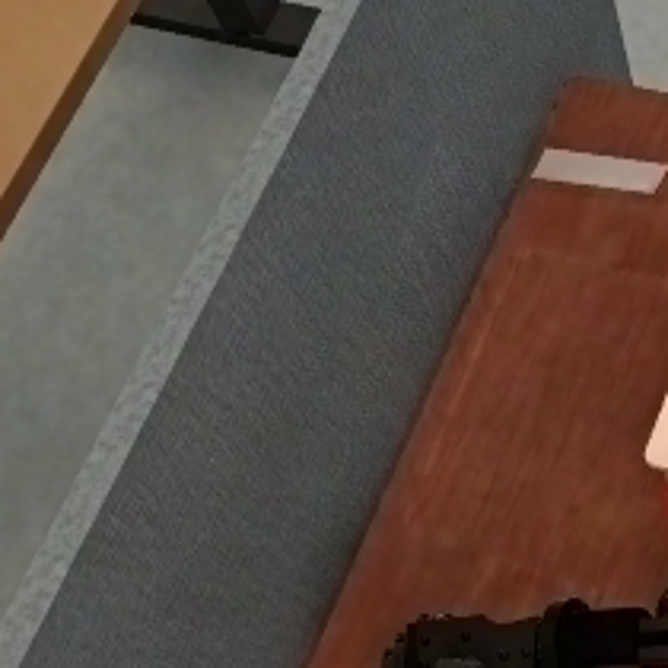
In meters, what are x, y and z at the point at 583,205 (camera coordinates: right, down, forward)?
(0.177, -0.091, 1.064)

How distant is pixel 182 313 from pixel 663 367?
14.80 inches

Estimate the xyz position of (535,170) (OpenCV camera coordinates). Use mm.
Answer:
(146, -119, 1089)

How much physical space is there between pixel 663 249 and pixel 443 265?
15.5 cm

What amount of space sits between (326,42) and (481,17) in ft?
0.616

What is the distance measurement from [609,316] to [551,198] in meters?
0.106

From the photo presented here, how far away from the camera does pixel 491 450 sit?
100.2 cm

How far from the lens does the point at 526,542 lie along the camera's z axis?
967 millimetres

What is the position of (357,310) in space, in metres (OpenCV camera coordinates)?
(0.015, -0.014, 0.910)

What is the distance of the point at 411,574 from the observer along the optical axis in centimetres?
98.1

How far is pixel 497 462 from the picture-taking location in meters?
0.997

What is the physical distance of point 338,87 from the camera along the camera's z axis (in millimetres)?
816

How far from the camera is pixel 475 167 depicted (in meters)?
1.013

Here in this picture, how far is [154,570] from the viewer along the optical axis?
77.9 cm

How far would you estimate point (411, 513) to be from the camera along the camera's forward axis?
0.999 m

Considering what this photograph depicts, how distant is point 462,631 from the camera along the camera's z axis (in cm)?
72.4
